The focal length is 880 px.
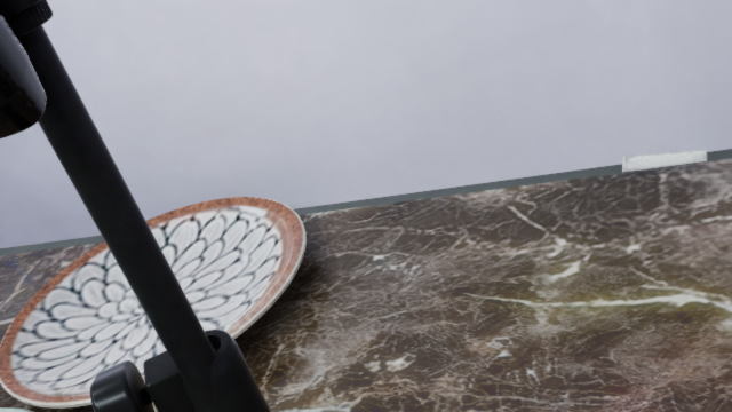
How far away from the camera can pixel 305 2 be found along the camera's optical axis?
59.5cm

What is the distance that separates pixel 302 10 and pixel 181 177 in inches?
7.64

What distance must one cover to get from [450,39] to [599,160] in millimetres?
132

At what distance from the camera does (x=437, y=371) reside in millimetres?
451

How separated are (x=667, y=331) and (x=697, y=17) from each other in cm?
20.9

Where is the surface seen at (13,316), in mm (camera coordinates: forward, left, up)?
(665, 268, -84)

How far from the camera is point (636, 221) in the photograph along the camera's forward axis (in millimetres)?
505

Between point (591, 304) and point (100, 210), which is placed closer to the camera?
point (100, 210)

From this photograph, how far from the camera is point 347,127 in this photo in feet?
2.107

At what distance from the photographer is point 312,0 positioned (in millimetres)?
593

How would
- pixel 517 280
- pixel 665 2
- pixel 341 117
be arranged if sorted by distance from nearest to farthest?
pixel 517 280, pixel 665 2, pixel 341 117

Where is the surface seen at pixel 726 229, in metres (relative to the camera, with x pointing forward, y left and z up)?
(0.471, -0.194, -0.013)

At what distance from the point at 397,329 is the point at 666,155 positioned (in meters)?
0.211

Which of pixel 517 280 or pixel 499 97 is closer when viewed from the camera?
pixel 517 280

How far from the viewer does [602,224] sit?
51.3 cm

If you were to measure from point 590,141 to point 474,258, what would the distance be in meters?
0.131

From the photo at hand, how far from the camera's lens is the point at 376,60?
0.604 m

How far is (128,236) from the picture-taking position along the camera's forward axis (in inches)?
9.08

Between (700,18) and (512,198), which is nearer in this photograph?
(700,18)

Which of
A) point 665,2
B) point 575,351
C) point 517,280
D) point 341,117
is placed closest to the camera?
point 575,351

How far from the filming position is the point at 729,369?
0.387 m

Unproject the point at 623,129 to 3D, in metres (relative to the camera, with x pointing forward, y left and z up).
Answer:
(0.579, -0.170, 0.050)

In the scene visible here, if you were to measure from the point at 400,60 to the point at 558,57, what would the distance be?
0.106 meters
